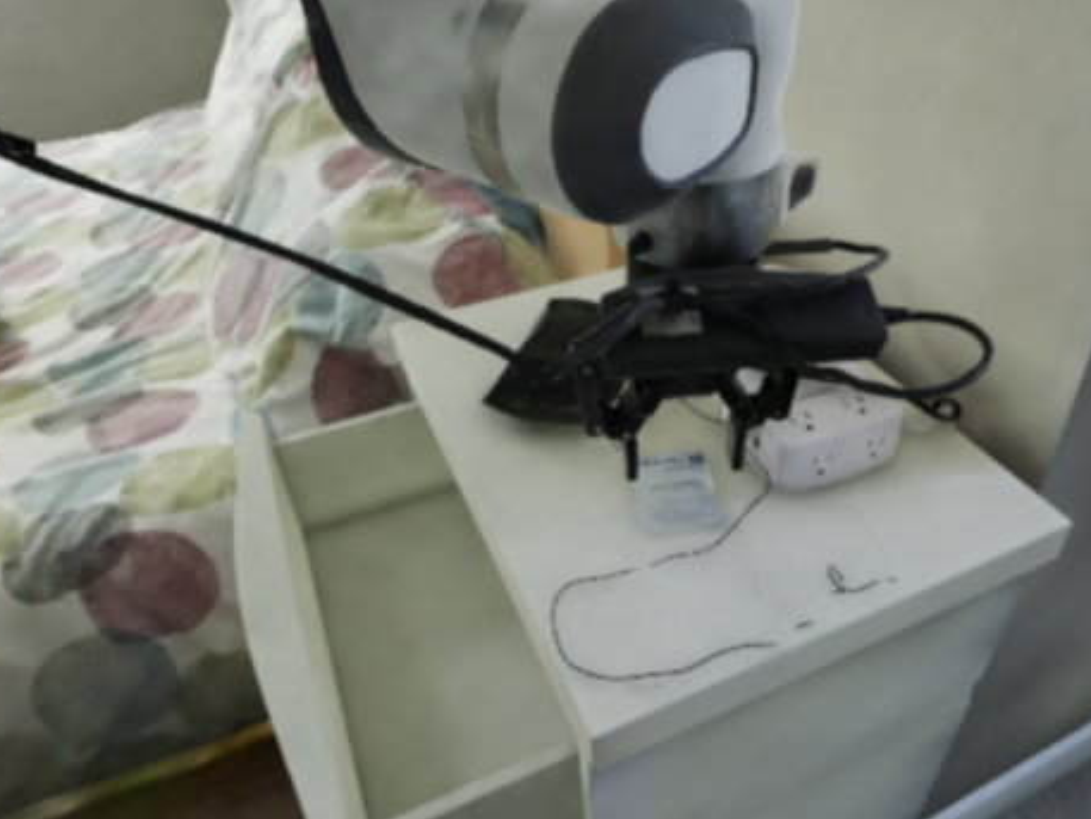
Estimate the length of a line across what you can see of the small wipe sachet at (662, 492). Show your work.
Real size ≈ 5.8 cm
Edges: (633, 496), (713, 486)
Size in pixels = √((713 − 633)² + (496 − 486)²) = 81 px
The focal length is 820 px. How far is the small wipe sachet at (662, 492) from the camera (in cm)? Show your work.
Depth = focal length × real size ÷ size in pixels = 820 × 5.8 ÷ 81 = 58.7 cm
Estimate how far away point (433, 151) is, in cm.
34.7
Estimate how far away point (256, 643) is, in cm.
54.0
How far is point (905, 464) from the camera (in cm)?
60.4
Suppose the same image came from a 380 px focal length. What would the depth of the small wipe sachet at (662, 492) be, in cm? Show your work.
Depth = focal length × real size ÷ size in pixels = 380 × 5.8 ÷ 81 = 27.2 cm
